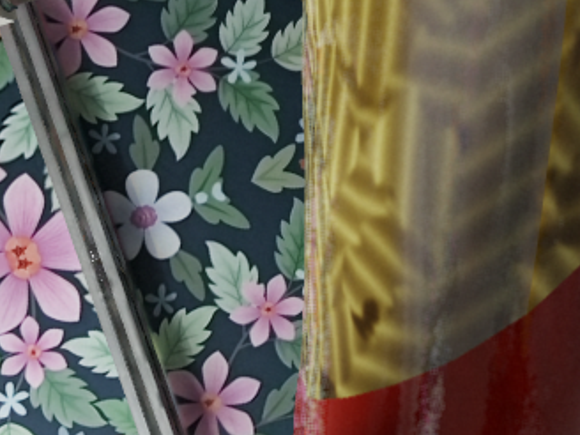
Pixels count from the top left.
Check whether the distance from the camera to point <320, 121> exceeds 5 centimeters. Yes.
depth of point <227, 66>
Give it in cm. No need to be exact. 72 centimeters.
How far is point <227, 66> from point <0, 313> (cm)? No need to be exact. 32 centimeters.
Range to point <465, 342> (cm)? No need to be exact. 5 centimeters.
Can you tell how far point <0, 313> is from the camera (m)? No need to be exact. 0.72 meters.
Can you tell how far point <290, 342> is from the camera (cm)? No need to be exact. 69 centimeters.
